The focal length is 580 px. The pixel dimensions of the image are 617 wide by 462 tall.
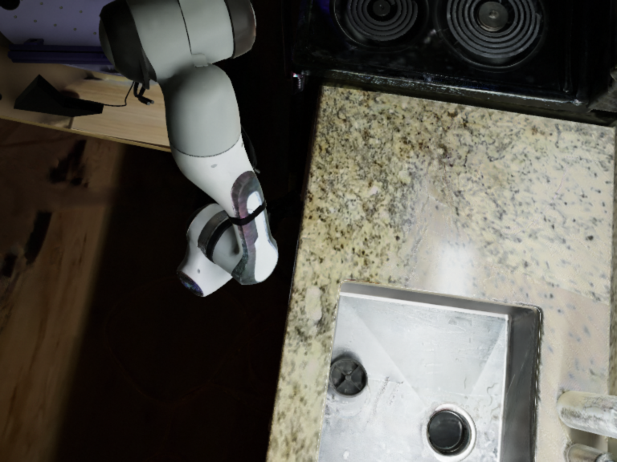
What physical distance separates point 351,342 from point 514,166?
19.32 inches

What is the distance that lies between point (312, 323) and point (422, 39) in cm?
59.8

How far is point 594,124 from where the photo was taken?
1195 millimetres

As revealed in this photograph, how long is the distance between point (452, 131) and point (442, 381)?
0.521 m

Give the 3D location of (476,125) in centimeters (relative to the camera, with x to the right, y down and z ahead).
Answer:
(34.0, -21.4, 116.9)

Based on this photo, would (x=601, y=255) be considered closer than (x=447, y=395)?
Yes

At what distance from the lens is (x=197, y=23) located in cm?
77.7

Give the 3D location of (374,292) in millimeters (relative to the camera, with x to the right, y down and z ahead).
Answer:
(138, 128, 1198)

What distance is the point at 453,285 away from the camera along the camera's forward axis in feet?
3.602

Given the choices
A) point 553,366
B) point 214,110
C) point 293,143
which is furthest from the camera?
point 293,143

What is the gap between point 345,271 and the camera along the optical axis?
1.094m

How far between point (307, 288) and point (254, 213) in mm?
219

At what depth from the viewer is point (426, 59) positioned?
1.135 metres

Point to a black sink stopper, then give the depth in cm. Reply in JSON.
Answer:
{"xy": [345, 373], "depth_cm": 119.1}

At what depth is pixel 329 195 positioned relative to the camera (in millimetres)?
1124

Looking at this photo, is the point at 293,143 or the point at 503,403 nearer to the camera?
the point at 503,403

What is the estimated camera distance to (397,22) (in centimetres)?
113.8

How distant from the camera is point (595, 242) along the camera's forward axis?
1128 mm
